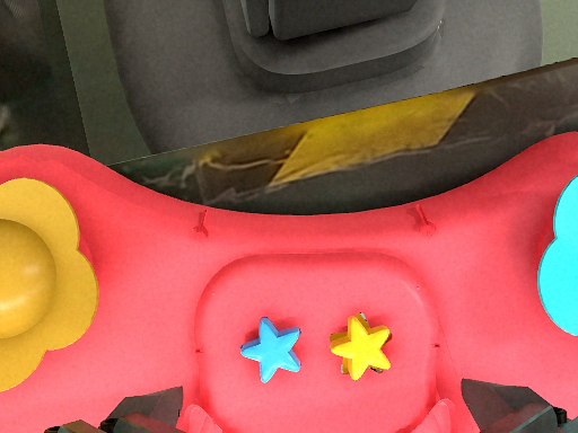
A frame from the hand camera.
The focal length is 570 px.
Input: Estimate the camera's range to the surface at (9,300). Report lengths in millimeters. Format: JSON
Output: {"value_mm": 200}
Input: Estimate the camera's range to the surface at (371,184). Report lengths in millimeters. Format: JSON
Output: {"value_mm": 253}
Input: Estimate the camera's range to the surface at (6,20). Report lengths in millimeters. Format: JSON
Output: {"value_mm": 775}
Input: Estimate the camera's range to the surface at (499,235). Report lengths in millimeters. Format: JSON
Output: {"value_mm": 228}
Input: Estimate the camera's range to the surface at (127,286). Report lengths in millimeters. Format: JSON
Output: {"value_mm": 227}
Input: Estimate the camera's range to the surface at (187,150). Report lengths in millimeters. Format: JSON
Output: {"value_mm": 254}
